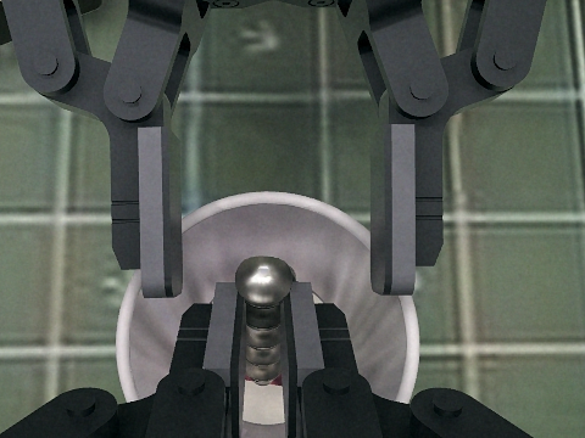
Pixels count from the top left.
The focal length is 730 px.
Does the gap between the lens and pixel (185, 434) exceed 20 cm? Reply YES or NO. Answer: NO
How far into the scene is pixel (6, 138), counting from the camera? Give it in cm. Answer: 27.4
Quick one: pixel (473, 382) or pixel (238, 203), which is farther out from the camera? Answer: pixel (473, 382)
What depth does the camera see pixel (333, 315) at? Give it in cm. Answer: 16.1
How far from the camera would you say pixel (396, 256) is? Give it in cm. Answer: 16.0
